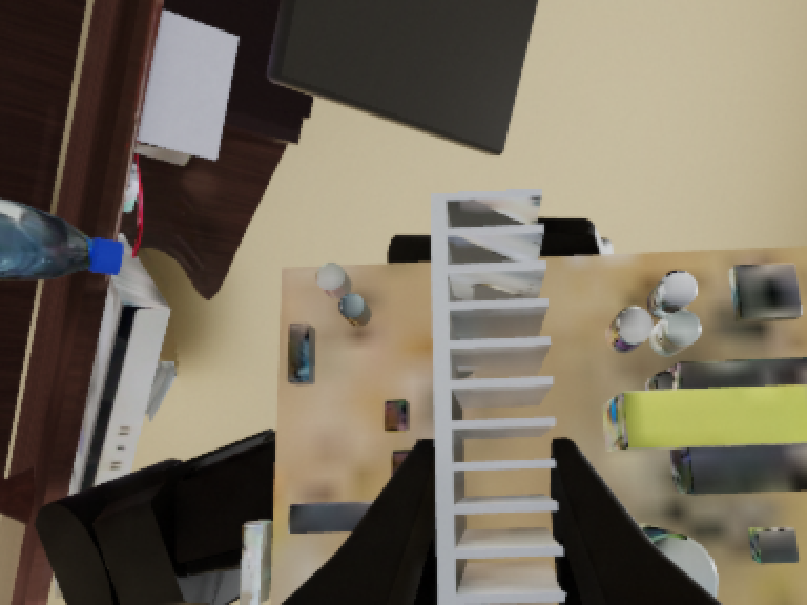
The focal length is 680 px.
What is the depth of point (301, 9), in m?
0.73
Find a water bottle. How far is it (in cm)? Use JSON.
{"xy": [36, 253], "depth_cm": 54.3}
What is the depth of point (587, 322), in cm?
14.3
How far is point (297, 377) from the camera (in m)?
0.14
